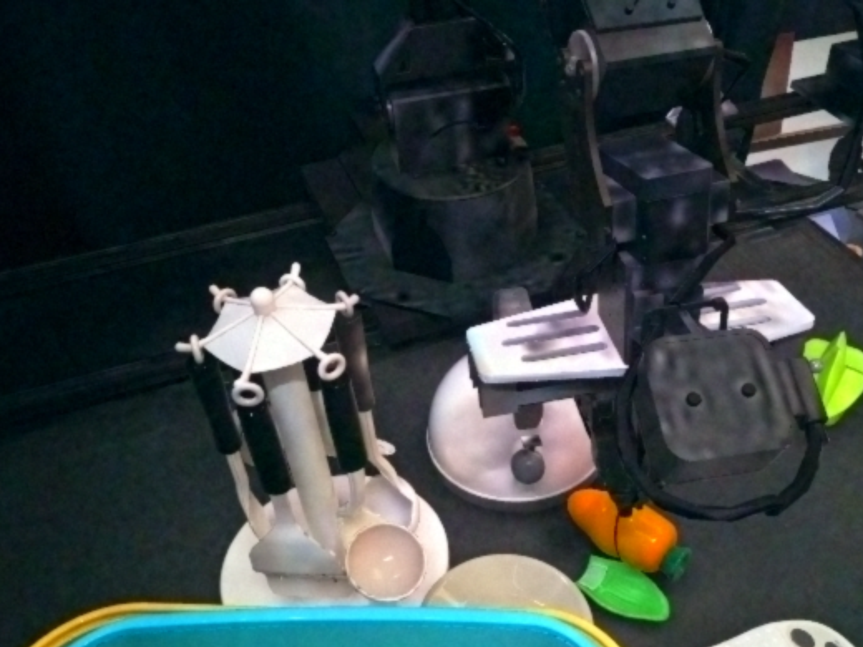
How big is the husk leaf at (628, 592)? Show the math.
Physical size ≈ 5.6 cm
Endpoints: (586, 569), (668, 615)
Size in pixels = √((668 − 586)² + (615 − 569)²) = 94 px
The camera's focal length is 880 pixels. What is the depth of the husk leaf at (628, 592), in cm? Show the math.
Depth = focal length × physical size ÷ size in pixels = 880 × 5.6 ÷ 94 = 52.4 cm
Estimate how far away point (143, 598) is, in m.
0.530
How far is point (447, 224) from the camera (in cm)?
65.7
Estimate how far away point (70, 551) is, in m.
0.557
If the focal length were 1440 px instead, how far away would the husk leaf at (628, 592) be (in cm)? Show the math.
Depth = focal length × physical size ÷ size in pixels = 1440 × 5.6 ÷ 94 = 85.8 cm
